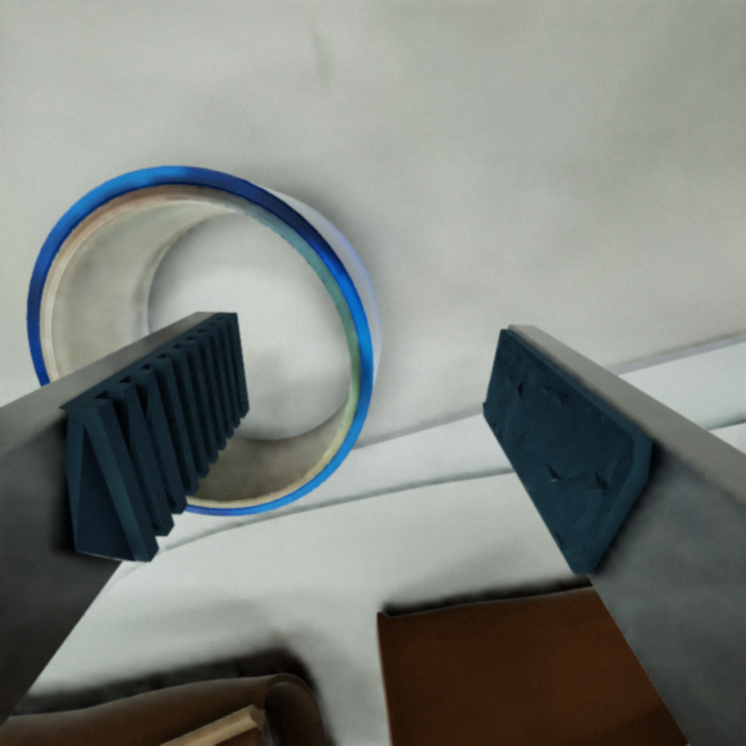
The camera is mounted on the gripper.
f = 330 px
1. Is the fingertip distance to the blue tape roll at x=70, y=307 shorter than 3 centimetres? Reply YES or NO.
NO
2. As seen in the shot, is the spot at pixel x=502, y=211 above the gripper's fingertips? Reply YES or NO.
YES
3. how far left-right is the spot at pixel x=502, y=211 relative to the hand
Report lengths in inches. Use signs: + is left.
-1.5
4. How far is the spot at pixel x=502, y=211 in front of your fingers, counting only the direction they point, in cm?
3.6
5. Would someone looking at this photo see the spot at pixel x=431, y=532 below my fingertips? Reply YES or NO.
YES
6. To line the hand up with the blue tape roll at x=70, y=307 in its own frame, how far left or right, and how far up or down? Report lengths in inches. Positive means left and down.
2.9, -0.5
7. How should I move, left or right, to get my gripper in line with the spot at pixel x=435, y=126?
right
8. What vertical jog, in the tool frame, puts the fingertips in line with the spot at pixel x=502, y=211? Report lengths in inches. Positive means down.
-1.3
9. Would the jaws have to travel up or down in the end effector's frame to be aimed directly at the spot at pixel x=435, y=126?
up
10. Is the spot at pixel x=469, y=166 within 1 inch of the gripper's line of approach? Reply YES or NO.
NO
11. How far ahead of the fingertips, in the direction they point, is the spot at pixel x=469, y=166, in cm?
3.6
